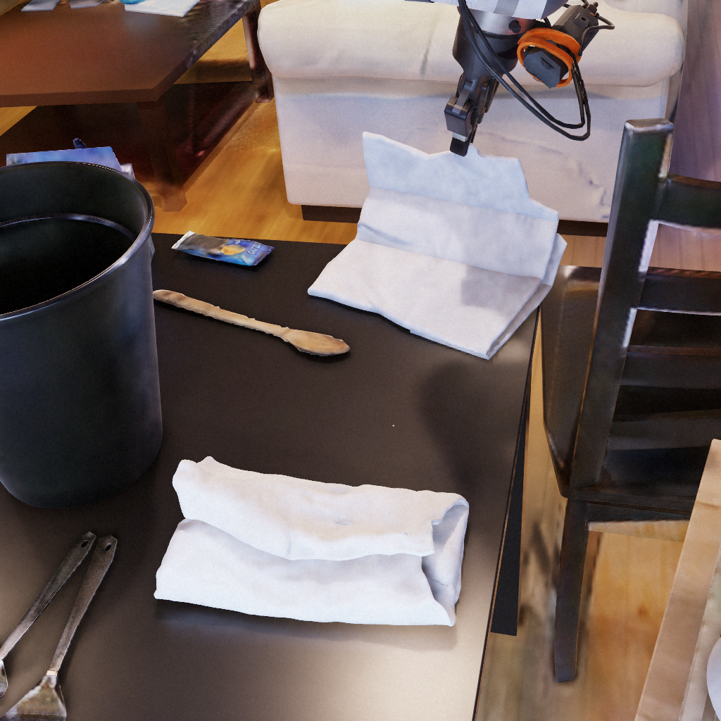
What is the depth value of the snack bar at pixel (186,243)? (Unit: m) Roughly is fine. Answer in a sentence.
From the viewpoint of this photo, the snack bar at pixel (186,243) is 1.28 m away.
Not the pixel distance, the real one: how far is the snack bar at pixel (186,243) from the surface at (406,176)? (Unit: m) Roughly is fine. Answer in a sentence.
A straight line from the snack bar at pixel (186,243) to the surface at (406,176) would be 0.32 m long.
Tell me the distance between the camera and the surface at (531,286). (Unit: m) Roughly is fine. Answer in a sentence.
Along the camera's viewing axis, the surface at (531,286) is 1.12 m out.
2 m: is the wooden spoon at pixel (297,338) farther than that from the camera? Yes or no?
no
From the camera, how far is the folded white towel at pixel (297,528)? (Unit: m) Roughly is fine. Answer in a sentence.
Relative to the camera, the folded white towel at pixel (297,528) sits at a depth of 0.80 m.
What depth would a depth sensor at the camera report for the metal spatula at pixel (48,688)? (Unit: m) Roughly is fine. Answer in a sentence.
The metal spatula at pixel (48,688) lies at roughly 0.75 m from the camera.
